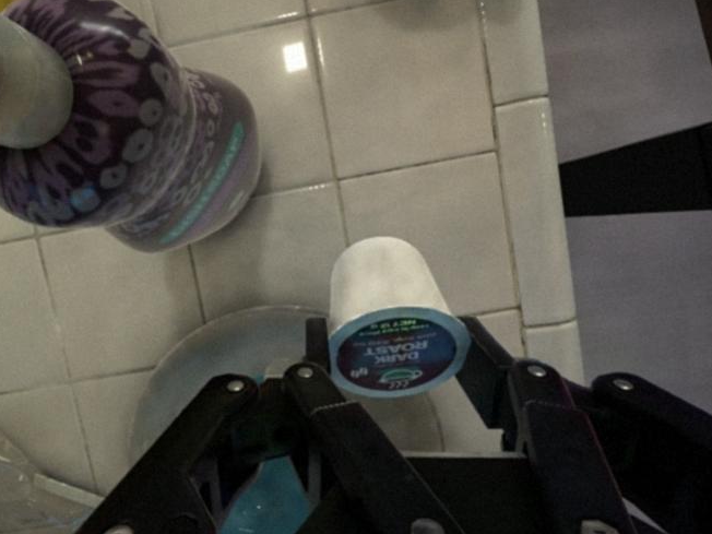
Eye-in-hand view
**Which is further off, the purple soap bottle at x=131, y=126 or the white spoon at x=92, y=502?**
The white spoon.

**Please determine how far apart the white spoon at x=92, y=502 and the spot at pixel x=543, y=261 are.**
About 0.370 m.

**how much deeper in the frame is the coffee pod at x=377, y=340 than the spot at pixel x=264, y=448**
About 0.033 m.

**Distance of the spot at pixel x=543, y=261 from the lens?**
About 0.335 m.

